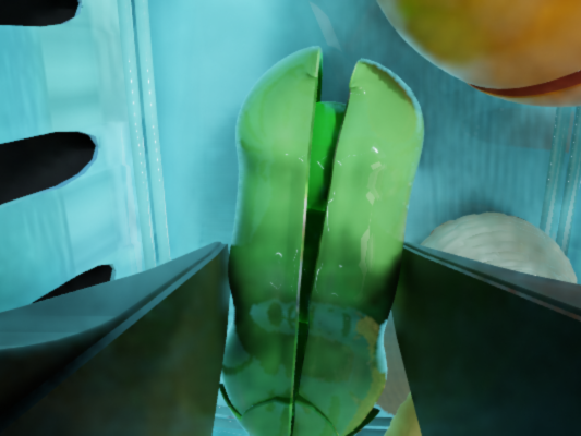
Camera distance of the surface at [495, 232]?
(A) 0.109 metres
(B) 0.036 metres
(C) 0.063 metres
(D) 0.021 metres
A
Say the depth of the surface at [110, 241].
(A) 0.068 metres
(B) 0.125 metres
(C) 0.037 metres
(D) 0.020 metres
B
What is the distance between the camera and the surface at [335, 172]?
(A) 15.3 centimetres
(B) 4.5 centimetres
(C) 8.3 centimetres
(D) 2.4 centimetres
C
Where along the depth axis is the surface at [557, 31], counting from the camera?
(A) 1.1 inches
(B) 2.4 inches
B
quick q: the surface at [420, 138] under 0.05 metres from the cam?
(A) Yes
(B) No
B
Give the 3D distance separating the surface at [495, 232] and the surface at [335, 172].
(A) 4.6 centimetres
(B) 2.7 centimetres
A
